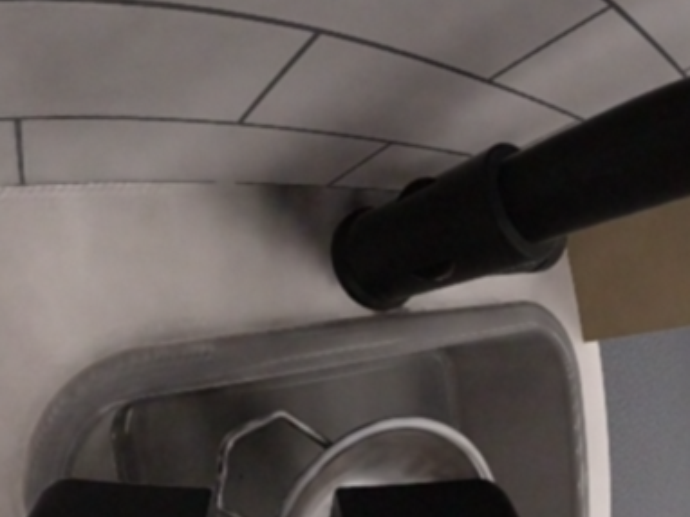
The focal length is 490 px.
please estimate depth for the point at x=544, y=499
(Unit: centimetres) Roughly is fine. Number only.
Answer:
22
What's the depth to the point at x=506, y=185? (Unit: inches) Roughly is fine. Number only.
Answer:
4
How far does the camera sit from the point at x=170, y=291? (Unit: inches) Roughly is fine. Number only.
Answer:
5
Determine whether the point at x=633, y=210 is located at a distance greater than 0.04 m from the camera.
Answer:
Yes
